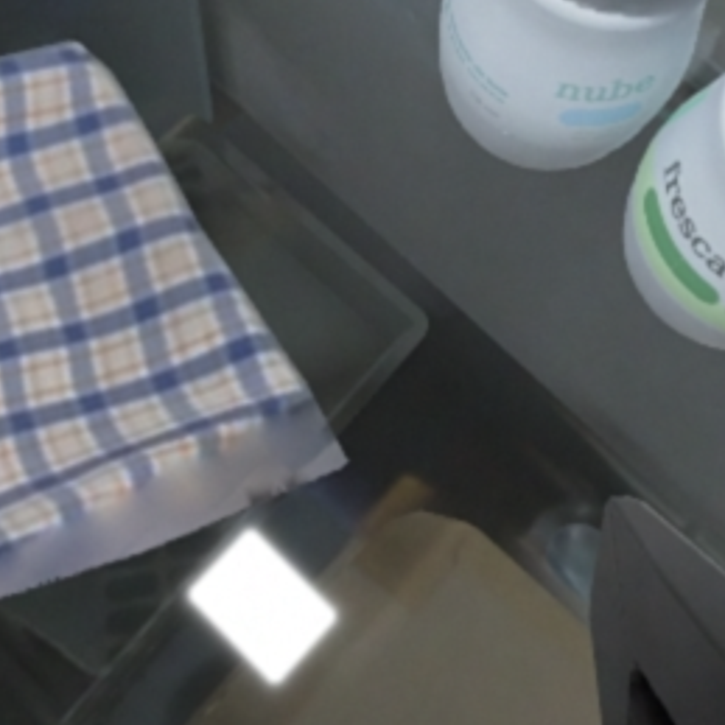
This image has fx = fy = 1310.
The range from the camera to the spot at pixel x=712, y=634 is 0.093 metres.
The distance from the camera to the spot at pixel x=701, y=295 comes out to 0.258 metres.
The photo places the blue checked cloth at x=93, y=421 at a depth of 0.282 metres.
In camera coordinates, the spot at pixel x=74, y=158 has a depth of 0.291 metres.
